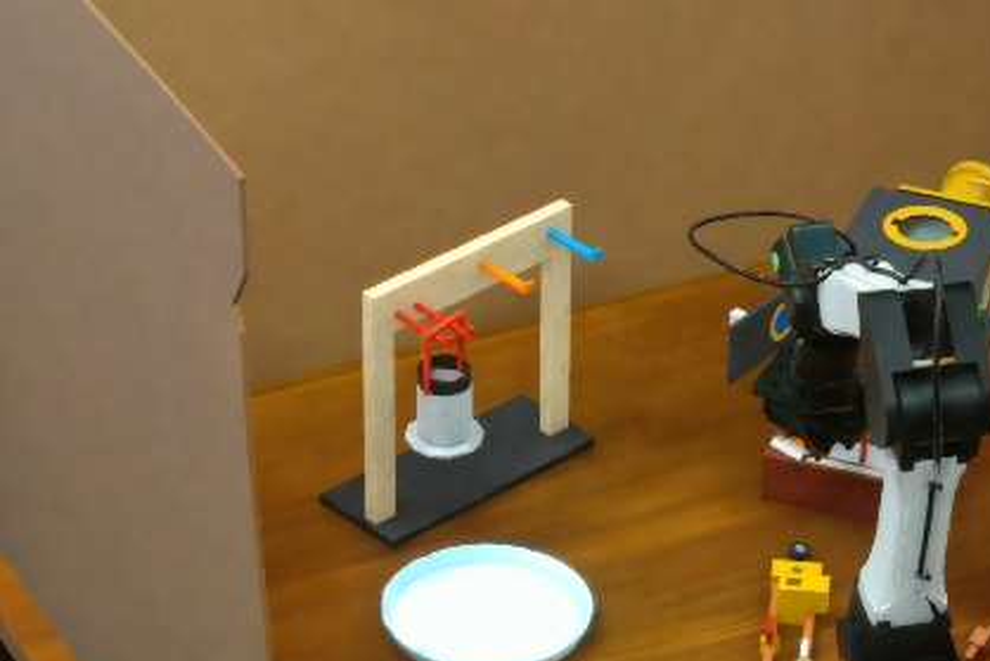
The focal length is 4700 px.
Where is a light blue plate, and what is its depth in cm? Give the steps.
Location: (441, 624)
Endpoints: (381, 612), (591, 612)
Span in the image = 591 - 381 = 210 px
Physical span ~ 18.3 cm
Depth = focal length * physical span / span in the image = 4700 * 18.3 / 210 = 409.6 cm
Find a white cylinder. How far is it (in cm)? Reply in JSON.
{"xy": [446, 382], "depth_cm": 410.8}
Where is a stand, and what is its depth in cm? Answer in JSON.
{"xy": [519, 434], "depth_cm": 435.5}
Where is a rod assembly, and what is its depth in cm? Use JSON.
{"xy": [794, 602], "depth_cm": 413.1}
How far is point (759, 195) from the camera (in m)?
4.60
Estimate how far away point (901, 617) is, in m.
3.85
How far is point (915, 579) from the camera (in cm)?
382.2
